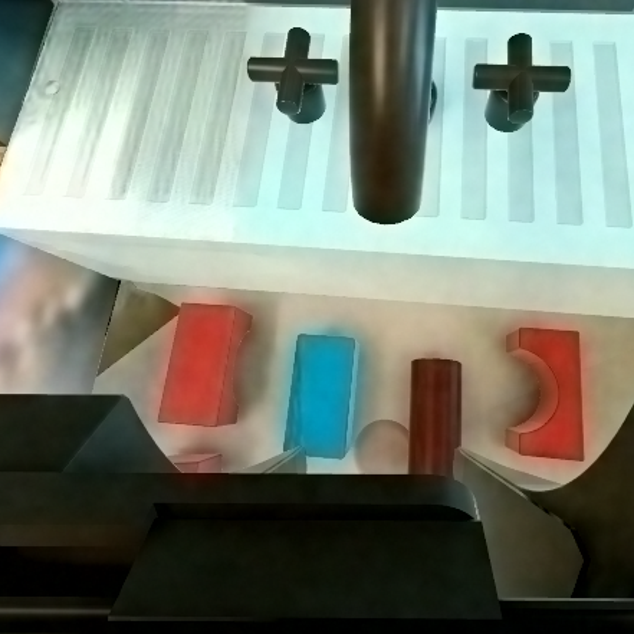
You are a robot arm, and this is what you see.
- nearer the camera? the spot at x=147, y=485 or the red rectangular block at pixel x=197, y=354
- The spot at x=147, y=485 is the nearer one.
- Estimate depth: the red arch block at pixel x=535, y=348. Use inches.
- Around 7.9 inches.
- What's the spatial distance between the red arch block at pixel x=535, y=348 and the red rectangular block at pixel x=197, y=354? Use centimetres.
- About 16.9 centimetres, straight-line.
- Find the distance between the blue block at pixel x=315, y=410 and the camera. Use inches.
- I'd say 8.7 inches.
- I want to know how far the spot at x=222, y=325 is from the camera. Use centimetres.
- About 23.7 centimetres.
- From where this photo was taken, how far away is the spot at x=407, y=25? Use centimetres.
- That's 5.7 centimetres.
